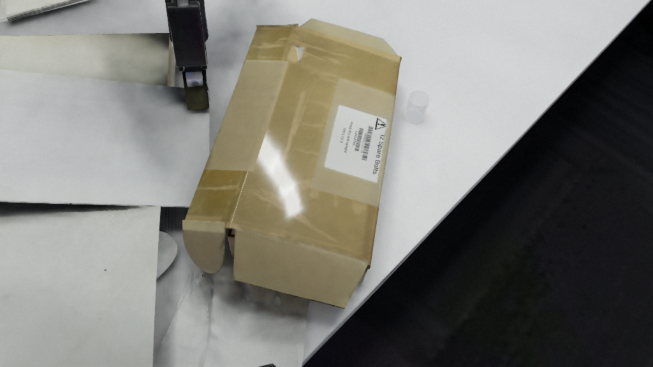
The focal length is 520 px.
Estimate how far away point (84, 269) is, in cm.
41.4
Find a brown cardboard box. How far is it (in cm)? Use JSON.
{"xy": [332, 146], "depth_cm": 48.5}
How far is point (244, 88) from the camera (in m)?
0.511
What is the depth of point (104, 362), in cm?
38.1
